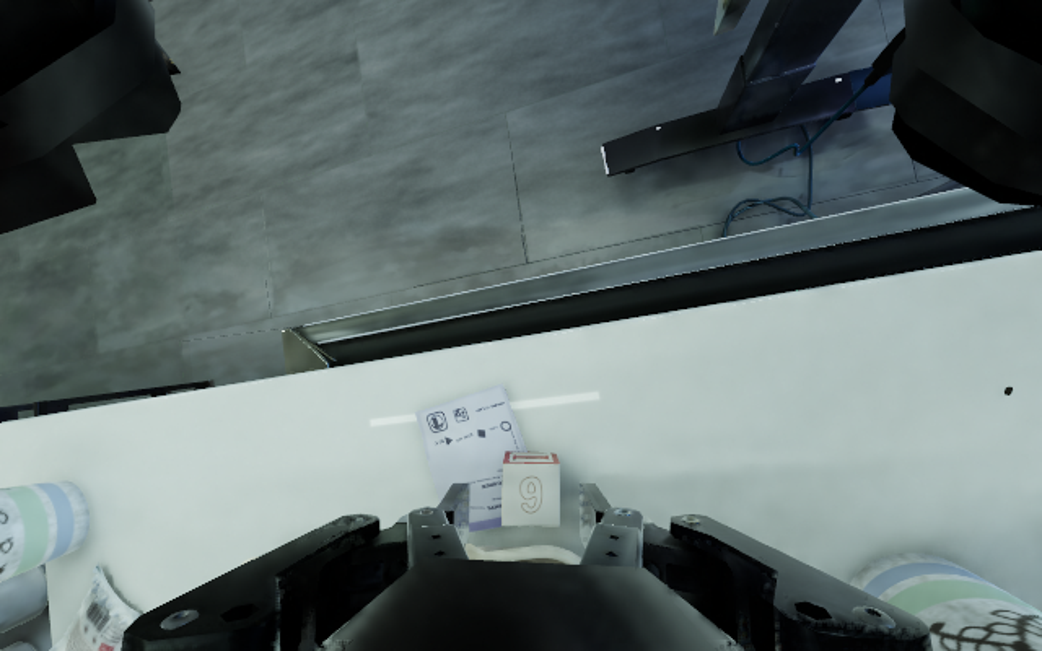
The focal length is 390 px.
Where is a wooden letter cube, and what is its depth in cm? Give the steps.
Pixel: (523, 480)
Edge pixels: (530, 452), (530, 526)
Size in pixels = 526 − 452 = 74 px
Actual size ≈ 3.6 cm
Distance = focal length × actual size ÷ size in pixels = 390 × 3.6 ÷ 74 = 19.0 cm
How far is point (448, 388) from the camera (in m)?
0.24
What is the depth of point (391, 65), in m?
1.25
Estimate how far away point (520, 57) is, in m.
1.14
